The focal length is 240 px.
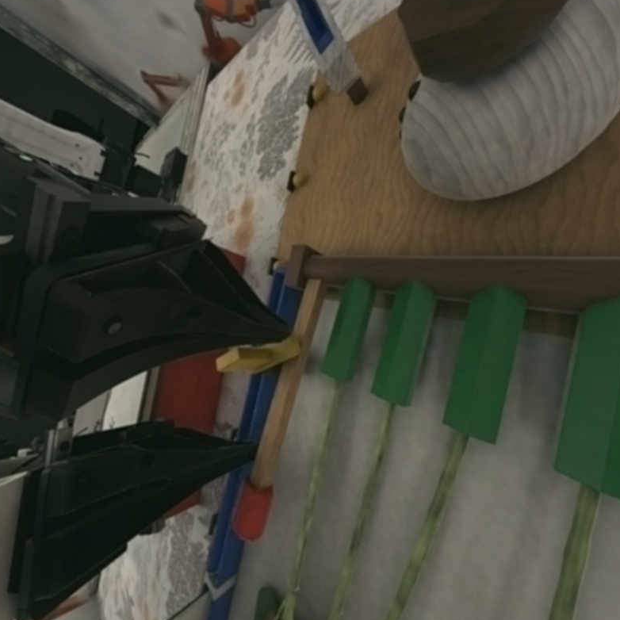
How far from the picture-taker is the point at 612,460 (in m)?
0.10

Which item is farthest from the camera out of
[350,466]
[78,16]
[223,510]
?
[78,16]

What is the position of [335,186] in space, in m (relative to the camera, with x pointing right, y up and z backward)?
(0.018, 0.118, -0.227)

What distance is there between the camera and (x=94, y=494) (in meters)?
0.11

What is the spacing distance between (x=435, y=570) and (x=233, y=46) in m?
0.81

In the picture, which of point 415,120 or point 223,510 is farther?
point 223,510

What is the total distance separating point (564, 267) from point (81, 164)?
22.82 inches

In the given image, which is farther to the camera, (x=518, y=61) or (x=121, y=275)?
(x=518, y=61)

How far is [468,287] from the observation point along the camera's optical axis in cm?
13.1

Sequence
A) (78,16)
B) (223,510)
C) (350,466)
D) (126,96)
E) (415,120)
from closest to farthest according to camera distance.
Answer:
(415,120) → (350,466) → (223,510) → (78,16) → (126,96)

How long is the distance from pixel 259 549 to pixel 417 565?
0.17 metres

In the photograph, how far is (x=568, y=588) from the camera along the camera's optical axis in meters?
0.10

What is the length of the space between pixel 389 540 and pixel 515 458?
9.2 cm

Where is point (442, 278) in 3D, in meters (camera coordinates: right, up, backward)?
(0.065, 0.017, -0.136)

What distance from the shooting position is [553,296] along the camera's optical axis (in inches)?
4.56

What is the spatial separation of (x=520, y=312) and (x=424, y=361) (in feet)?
0.20

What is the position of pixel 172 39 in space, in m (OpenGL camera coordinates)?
(-0.309, 0.595, -0.455)

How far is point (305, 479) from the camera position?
0.20 metres

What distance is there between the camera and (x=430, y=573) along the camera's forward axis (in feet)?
0.50

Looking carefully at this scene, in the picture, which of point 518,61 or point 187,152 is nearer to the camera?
point 518,61

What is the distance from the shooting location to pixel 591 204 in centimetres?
13.9

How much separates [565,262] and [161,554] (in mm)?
547

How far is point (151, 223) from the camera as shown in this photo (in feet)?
0.29
